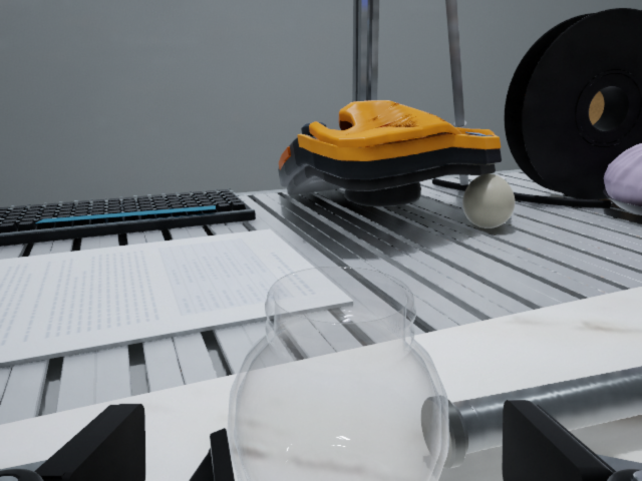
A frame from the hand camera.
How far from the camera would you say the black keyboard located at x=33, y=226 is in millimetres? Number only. 535
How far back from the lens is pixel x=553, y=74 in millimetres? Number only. 635
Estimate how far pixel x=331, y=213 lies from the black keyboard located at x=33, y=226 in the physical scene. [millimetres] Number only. 328
